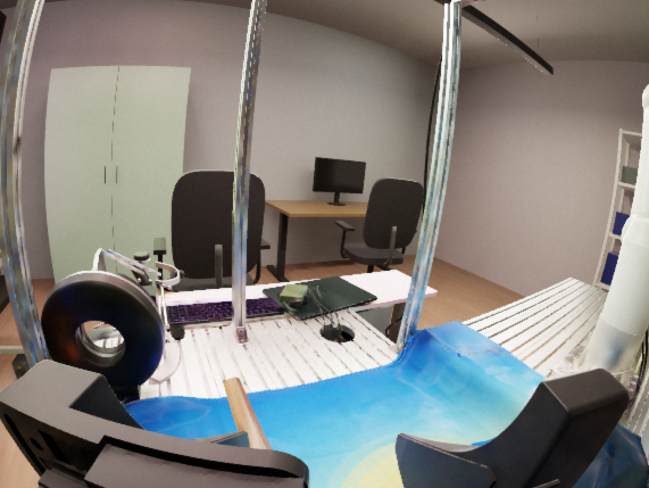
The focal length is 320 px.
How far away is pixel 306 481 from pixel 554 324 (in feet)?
3.77

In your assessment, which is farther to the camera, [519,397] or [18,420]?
[519,397]

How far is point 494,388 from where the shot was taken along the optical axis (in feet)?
1.83

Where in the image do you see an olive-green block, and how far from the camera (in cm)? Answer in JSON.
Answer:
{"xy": [292, 296], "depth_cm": 99.8}

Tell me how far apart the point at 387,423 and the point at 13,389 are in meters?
0.63

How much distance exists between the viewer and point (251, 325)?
2.847ft

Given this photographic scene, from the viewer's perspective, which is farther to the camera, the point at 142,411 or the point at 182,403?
the point at 182,403

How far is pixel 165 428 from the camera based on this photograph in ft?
1.50

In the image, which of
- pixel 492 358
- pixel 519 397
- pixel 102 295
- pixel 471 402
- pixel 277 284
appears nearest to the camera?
pixel 102 295

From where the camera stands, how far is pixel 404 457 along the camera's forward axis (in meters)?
0.12

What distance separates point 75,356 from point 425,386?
2.350 ft

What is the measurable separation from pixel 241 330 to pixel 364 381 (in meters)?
0.33

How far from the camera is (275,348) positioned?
77.4cm

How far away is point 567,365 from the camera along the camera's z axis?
1.917ft

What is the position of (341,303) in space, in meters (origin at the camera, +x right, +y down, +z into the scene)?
(0.056, 0.193, 1.049)

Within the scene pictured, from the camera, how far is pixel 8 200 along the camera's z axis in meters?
0.25

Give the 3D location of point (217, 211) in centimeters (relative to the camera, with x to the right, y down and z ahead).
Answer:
(-50.4, -15.6, 147.1)

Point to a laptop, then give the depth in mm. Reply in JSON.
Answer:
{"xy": [347, 295], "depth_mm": 1116}

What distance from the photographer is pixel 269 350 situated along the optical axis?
2.497 feet
